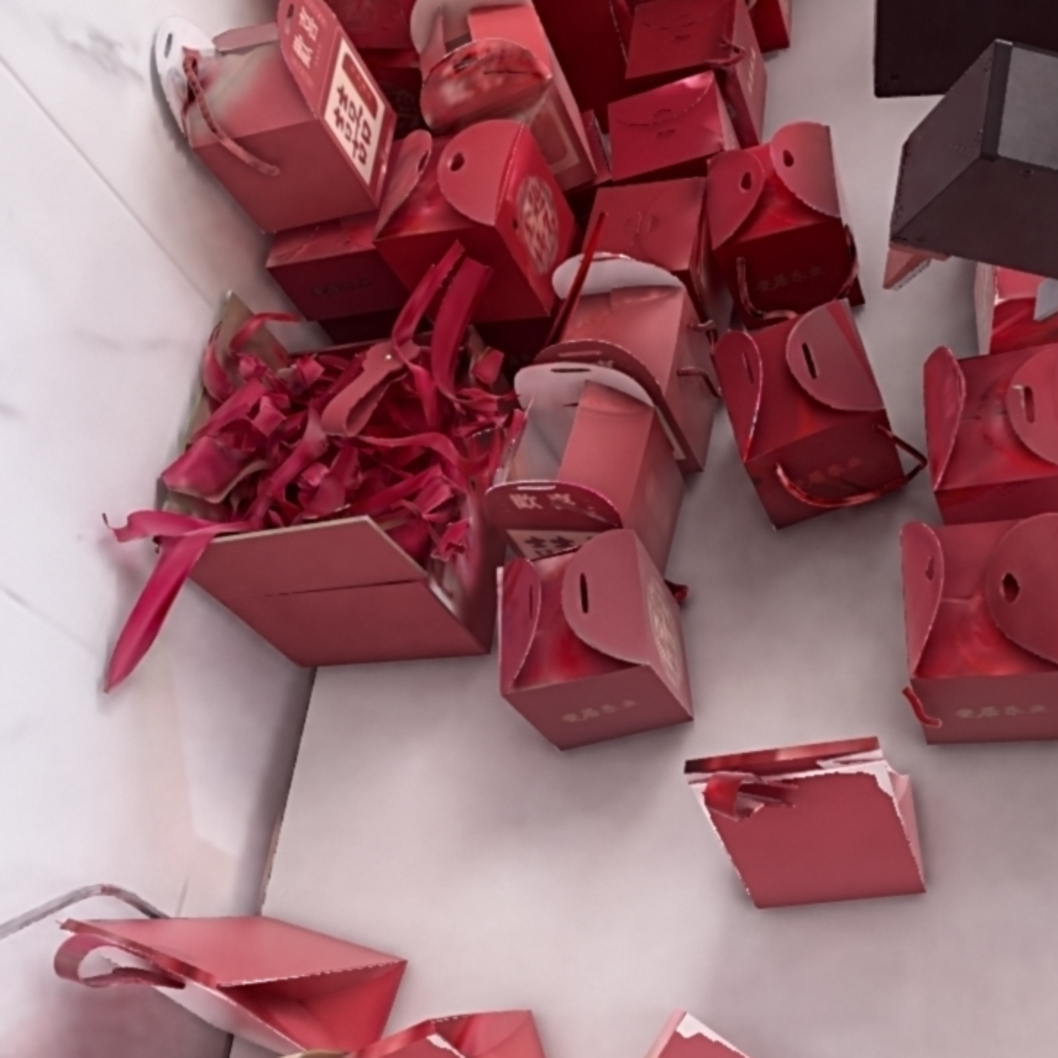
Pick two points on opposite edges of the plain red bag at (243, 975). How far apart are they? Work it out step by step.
Actual size ≈ 18.7 cm
Opposite edges: (64, 919), (387, 1020)
Size in pixels = √((387 - 64)² + (1020 - 919)²) = 338 px
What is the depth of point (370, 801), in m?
0.811
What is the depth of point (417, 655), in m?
0.850
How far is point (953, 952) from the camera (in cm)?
65.7
